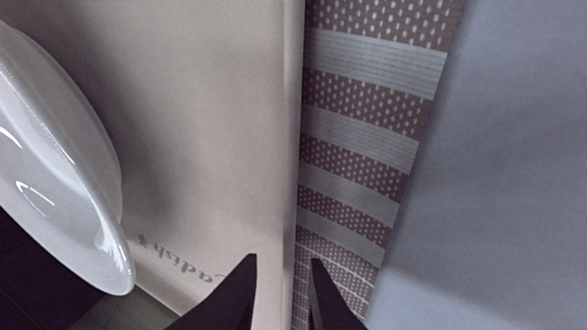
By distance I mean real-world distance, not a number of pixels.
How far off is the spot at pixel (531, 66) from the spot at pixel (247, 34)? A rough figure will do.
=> Approximately 0.07m
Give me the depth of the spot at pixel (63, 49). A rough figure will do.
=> Approximately 0.15m
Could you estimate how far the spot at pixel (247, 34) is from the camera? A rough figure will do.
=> Approximately 0.09m
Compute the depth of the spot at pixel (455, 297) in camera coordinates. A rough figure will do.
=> Approximately 0.11m
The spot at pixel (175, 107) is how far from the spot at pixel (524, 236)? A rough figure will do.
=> Approximately 0.12m
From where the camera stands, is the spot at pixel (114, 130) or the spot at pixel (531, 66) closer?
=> The spot at pixel (531, 66)
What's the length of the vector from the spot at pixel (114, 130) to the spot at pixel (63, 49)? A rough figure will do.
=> Approximately 0.04m
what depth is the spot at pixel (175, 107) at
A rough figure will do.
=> Approximately 0.13m
